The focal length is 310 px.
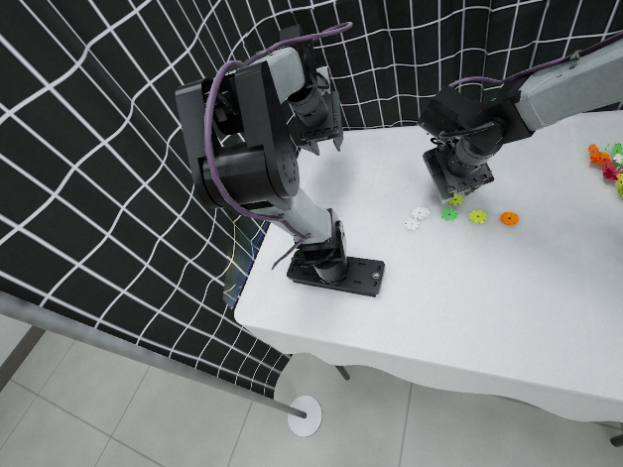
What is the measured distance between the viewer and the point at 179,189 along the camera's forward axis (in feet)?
1.879

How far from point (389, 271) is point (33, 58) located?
61.2 centimetres

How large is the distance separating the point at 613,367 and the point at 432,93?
63.5 cm

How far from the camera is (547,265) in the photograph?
1.792 feet

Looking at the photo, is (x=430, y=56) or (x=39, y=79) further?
(x=430, y=56)

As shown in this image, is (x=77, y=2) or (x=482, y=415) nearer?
(x=77, y=2)

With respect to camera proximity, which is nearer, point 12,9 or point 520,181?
point 12,9

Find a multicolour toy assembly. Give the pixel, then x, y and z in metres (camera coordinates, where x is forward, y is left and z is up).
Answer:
(622, 181), at (0.569, -0.567, 0.094)

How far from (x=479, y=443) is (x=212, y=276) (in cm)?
100.7

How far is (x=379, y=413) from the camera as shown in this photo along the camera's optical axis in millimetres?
1132

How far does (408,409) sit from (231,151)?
1155 millimetres

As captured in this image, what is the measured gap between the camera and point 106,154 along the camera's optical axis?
0.456 metres

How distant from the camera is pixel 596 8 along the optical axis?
0.559 metres

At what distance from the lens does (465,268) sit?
587mm

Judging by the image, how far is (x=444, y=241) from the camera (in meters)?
0.631

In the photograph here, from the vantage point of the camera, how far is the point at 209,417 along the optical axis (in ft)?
4.289

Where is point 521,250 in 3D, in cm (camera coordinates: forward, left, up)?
(57.4, -38.5, -3.1)

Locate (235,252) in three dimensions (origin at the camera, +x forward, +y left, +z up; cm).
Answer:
(73.9, 17.9, -4.4)
